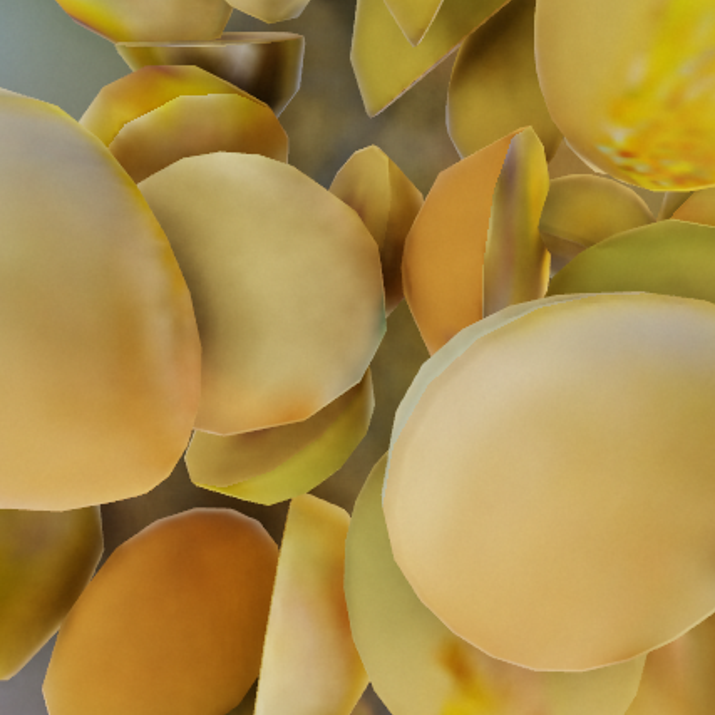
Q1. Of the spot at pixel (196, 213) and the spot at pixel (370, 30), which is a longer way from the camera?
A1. the spot at pixel (370, 30)

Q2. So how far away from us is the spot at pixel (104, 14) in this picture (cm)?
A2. 9.0 centimetres

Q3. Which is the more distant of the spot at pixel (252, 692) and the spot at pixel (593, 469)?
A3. the spot at pixel (252, 692)

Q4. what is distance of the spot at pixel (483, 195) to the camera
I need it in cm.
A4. 5.4 centimetres

